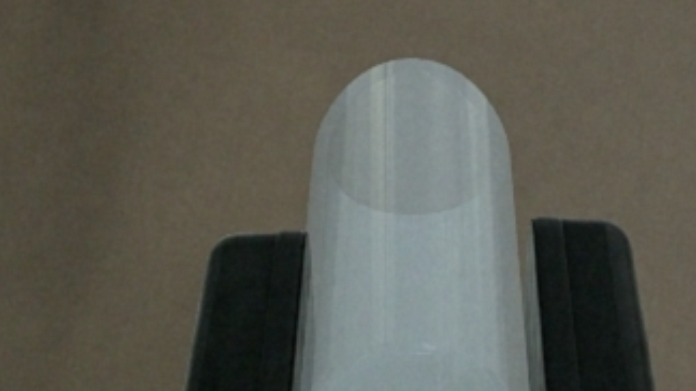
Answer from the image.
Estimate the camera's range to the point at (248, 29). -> 353 millimeters
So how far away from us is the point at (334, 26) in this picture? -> 352 millimeters
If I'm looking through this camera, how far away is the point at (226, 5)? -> 357 millimeters
